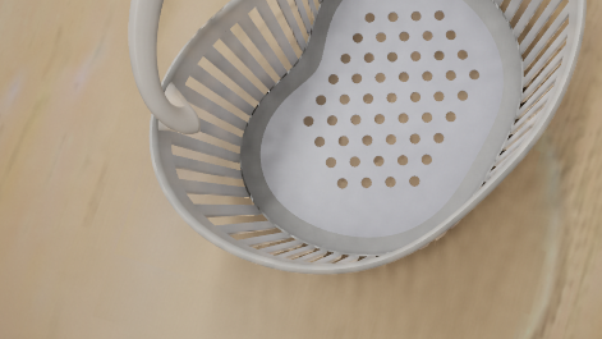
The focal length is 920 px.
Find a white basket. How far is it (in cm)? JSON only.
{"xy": [491, 111], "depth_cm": 35.2}
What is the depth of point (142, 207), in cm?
35.0
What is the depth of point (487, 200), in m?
0.348
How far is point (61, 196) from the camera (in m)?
0.351
